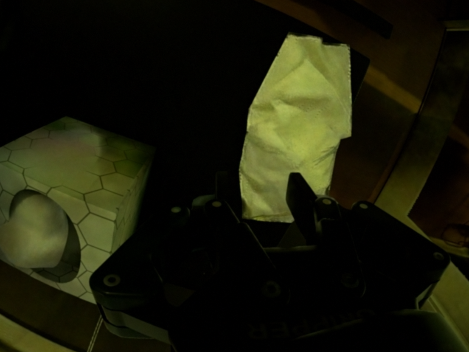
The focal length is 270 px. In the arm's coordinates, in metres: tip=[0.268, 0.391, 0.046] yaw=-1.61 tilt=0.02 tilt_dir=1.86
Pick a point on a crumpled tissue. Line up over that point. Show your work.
Crumpled tissue: pixel (310, 93)
Where the gripper would land: (242, 137)
Gap right in the picture ≈ 0.060 m
Gap up in the picture ≈ 0.049 m
Picture right, in the arm's axes = (cos(yaw), sin(yaw)) = (cos(-1.61), sin(-1.61)) = (-0.039, -0.999)
Picture up, in the arm's axes = (-sin(yaw), cos(yaw)) = (0.999, -0.039)
Move = gap right × picture right + gap up × picture up = 0.060 × (-0.039, -0.999) + 0.049 × (0.999, -0.039) = (0.047, -0.062) m
Target = tip + move = (0.268, 0.391) + (0.047, -0.062) = (0.315, 0.329) m
Distance to move = √(0.047² + (-0.062)²) = 0.078 m
Lined up before moving (within 0.02 m)? 0.078 ≥ 0.02, so no
